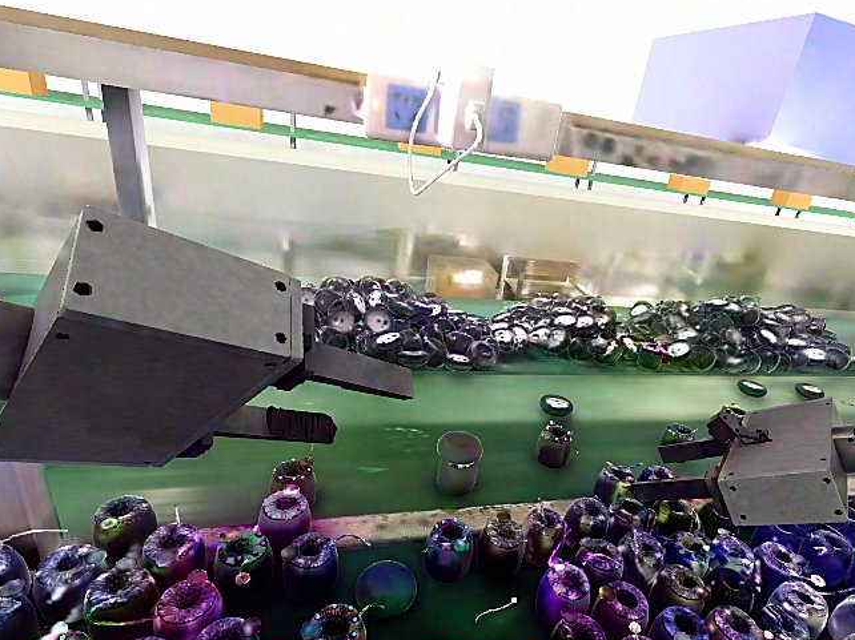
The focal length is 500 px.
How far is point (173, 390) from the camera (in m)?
0.218
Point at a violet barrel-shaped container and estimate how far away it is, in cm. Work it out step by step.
Location: (571, 588)
Opposite edges: (538, 587), (583, 572)
Apparent span = sqrt((583 - 538)^2 + (587 - 572)^2) = 47 px
True span: about 4.9 cm
Depth = focal length * true span / apparent span = 500 * 4.9 / 47 = 52.1 cm
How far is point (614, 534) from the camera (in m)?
0.599
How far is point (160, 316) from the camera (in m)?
0.177
